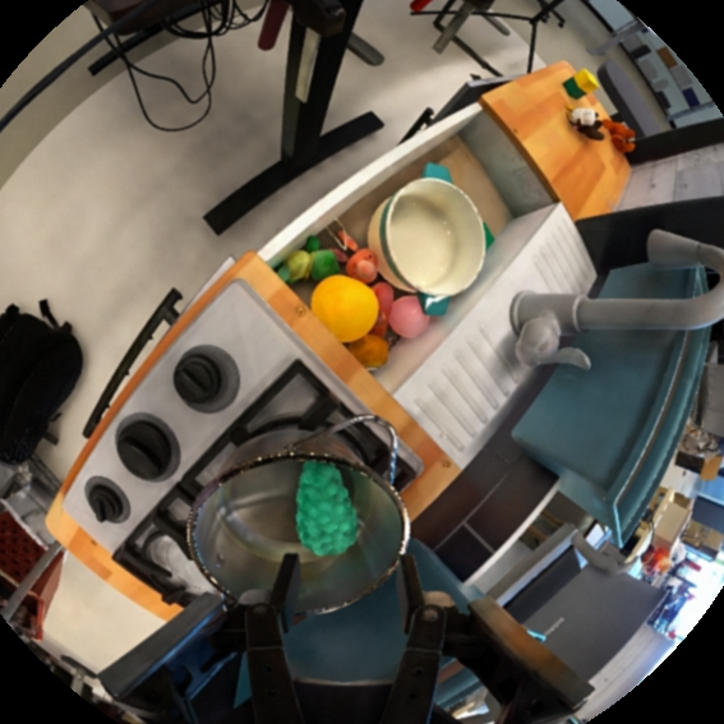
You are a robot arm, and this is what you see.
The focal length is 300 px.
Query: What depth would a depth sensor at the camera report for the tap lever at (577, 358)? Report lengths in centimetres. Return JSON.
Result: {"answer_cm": 18.1}
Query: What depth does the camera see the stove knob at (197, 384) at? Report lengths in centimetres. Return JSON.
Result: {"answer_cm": 17.5}
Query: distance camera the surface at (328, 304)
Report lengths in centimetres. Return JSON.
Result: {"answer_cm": 25.2}
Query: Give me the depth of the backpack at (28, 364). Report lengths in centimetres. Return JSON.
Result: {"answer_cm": 45.7}
